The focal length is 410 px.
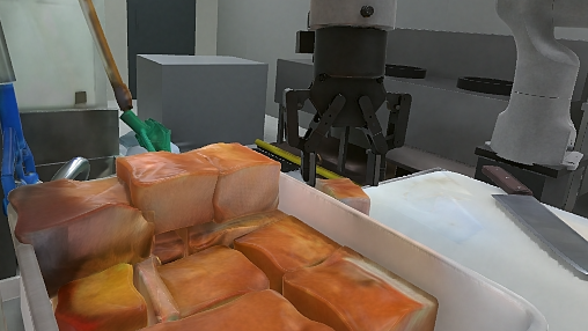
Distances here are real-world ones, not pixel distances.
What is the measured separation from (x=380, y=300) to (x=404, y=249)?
0.05 meters

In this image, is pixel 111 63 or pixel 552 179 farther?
pixel 111 63

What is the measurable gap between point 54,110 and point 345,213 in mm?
945

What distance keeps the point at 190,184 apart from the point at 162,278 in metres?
0.08

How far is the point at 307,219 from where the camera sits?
419 millimetres

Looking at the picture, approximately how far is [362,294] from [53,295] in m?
0.22

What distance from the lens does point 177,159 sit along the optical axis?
0.39 meters

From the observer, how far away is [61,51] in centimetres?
100.8

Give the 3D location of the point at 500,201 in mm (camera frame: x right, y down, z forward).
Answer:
(285, 49, 580)

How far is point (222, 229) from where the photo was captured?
1.292ft

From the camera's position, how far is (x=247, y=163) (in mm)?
395

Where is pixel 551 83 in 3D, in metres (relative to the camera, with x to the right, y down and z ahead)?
(0.509, -0.163, 0.814)

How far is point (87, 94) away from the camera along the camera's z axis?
1.08 meters

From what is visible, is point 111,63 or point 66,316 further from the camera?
point 111,63

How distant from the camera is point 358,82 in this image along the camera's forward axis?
16.80 inches

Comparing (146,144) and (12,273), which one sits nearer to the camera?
(146,144)

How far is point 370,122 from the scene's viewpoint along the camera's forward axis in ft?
1.42
